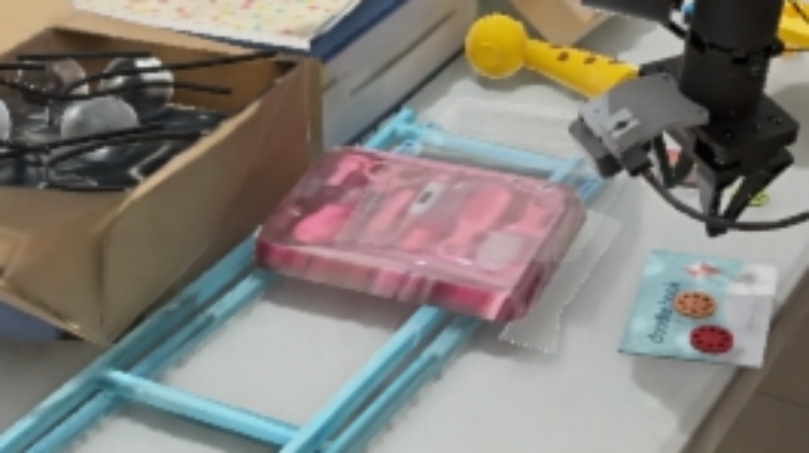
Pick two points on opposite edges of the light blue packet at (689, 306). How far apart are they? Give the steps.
Physical size ≈ 9.4 cm
Edges: (636, 300), (769, 317)
Size in pixels = √((769 - 636)² + (317 - 300)²) = 134 px
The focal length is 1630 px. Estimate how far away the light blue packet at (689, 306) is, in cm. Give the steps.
Depth = focal length · physical size / size in pixels = 1630 · 9.4 / 134 = 114.3 cm
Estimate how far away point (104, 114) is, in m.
1.224
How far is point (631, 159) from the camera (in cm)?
106.0
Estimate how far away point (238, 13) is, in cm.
139.5
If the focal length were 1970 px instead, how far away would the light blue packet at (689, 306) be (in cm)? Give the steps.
Depth = focal length · physical size / size in pixels = 1970 · 9.4 / 134 = 138.2 cm
